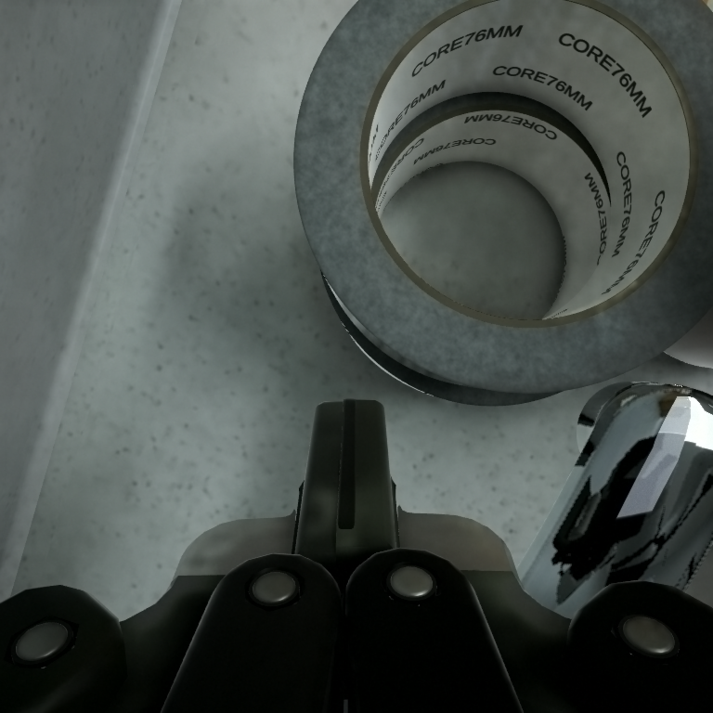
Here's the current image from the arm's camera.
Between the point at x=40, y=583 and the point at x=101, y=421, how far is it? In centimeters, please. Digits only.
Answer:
7.0
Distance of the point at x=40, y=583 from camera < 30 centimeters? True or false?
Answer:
true
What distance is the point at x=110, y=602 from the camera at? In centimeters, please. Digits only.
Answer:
25.1
